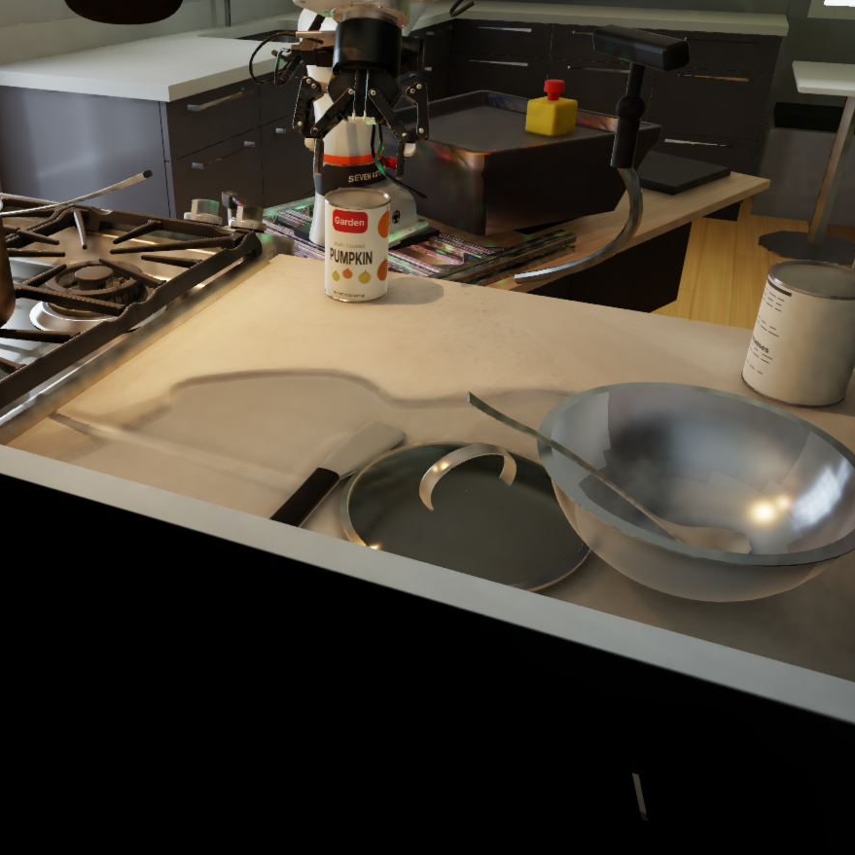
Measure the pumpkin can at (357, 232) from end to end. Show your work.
Real span ≈ 13.5 cm
Opposite edges: (357, 187), (357, 303)
Span in pixels = 303 − 187 = 116 px
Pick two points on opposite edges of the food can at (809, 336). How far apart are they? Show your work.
Real span ≈ 14.3 cm
Opposite edges: (791, 406), (829, 262)
Span in pixels = √((829 − 791)² + (406 − 262)²) = 149 px
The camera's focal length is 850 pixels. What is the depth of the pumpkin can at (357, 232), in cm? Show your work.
Depth = focal length × real span / span in pixels = 850 × 13.5 / 116 = 98.9 cm
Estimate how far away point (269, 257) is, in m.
1.11
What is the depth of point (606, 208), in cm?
164.6
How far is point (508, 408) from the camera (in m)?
0.77
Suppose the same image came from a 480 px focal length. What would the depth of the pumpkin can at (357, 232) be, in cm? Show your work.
Depth = focal length × real span / span in pixels = 480 × 13.5 / 116 = 55.9 cm
